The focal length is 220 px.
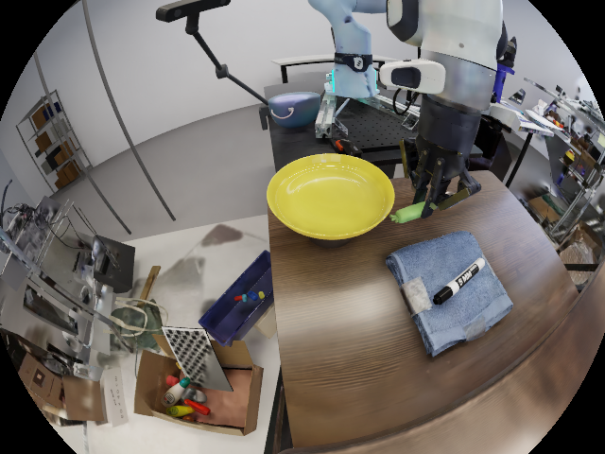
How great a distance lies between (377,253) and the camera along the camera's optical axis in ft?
1.090

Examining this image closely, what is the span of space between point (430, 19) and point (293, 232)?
358 mm

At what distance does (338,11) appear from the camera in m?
0.387

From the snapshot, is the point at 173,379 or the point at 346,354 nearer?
the point at 346,354

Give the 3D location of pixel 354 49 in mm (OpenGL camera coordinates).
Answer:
(149, 504, -473)

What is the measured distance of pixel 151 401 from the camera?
0.530m

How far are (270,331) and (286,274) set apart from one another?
65.5 cm

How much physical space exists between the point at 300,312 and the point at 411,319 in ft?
0.502

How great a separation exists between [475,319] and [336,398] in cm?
21.4

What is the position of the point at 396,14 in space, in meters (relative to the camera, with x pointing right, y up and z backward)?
(0.111, 0.250, -0.156)

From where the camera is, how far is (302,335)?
0.259m

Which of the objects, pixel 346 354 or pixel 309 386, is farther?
pixel 346 354

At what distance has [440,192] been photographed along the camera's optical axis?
255mm

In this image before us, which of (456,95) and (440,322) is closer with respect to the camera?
(456,95)

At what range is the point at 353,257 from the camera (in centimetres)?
33.1

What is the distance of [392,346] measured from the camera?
23.5 centimetres

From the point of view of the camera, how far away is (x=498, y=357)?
0.608 feet
